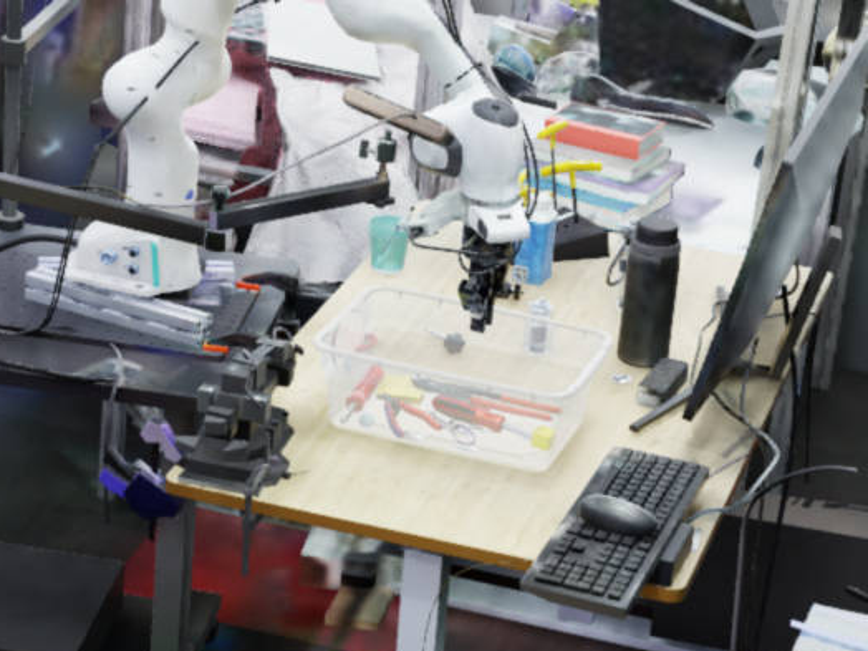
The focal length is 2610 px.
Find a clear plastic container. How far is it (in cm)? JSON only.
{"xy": [522, 378], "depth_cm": 395.0}
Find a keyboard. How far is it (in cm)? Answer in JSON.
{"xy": [597, 582], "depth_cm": 335.7}
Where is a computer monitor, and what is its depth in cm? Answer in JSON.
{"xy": [771, 252], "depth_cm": 369.8}
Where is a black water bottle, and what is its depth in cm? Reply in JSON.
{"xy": [640, 302], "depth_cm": 406.7}
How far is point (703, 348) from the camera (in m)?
4.199
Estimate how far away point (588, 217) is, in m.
4.708
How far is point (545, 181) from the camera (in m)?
4.777
